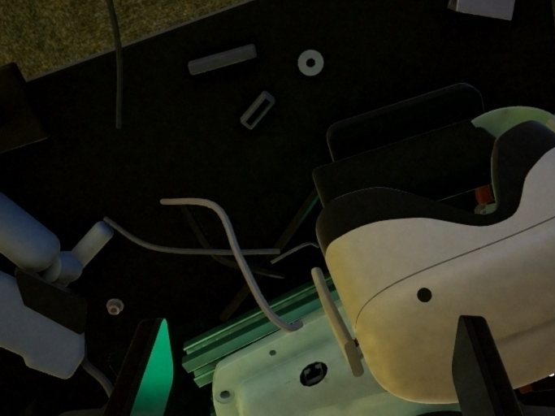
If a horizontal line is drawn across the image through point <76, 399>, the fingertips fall above it.
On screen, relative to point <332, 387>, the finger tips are higher.
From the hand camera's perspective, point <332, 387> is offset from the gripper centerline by 0.219 meters down.
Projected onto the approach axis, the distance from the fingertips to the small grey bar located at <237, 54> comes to 0.276 meters.
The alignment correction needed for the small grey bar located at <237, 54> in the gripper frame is 0.052 meters to the left and 0.002 meters up.
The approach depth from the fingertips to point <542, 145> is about 0.163 meters.
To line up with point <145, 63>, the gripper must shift left.
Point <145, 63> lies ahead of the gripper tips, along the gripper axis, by 0.278 meters.
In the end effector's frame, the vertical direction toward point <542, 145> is down.
